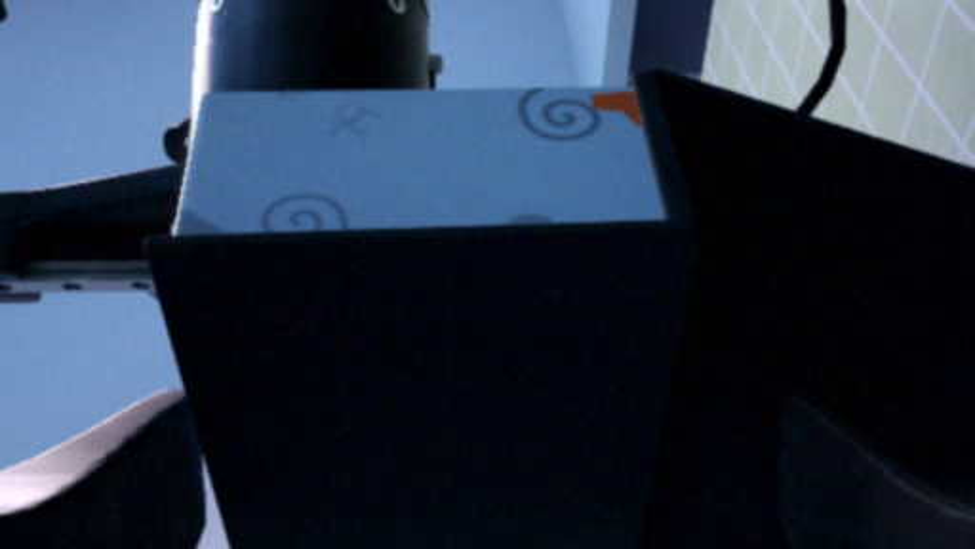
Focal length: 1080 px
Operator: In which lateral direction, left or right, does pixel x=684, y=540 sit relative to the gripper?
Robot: right
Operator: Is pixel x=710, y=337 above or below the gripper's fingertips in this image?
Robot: above
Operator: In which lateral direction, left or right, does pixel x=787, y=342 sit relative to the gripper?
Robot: right
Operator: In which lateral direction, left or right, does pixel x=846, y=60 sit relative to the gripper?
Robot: right
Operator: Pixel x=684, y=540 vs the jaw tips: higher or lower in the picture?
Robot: lower
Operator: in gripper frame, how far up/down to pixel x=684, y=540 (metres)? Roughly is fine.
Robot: down by 0.04 meters
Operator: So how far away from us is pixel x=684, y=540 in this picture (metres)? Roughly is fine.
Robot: around 0.22 meters
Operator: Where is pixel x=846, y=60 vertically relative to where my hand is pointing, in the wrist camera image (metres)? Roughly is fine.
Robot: up by 0.01 meters
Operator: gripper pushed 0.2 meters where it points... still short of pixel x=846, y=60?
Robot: yes
